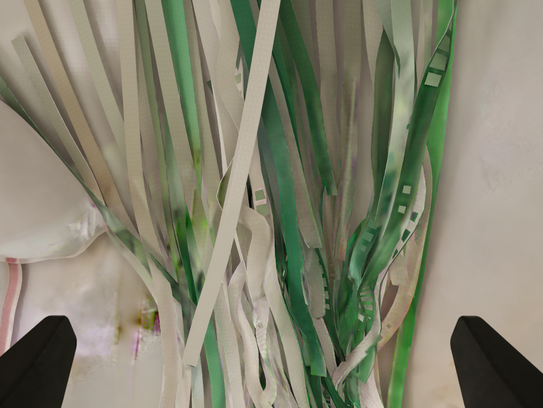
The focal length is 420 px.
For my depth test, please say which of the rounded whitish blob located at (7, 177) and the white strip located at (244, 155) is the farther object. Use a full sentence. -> Of the rounded whitish blob located at (7, 177) and the white strip located at (244, 155), the camera is farther from the rounded whitish blob.
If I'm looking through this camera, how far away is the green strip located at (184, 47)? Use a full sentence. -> The photo places the green strip located at (184, 47) at a depth of 23.9 centimeters.
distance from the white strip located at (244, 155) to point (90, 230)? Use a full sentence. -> A string stretched from the white strip located at (244, 155) to point (90, 230) would measure 12.6 centimeters.
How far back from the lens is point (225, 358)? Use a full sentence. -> Point (225, 358) is at a depth of 27.0 centimeters.
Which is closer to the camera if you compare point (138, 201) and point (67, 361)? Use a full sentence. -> Checking point (138, 201) against point (67, 361), the one with less depth is point (67, 361).
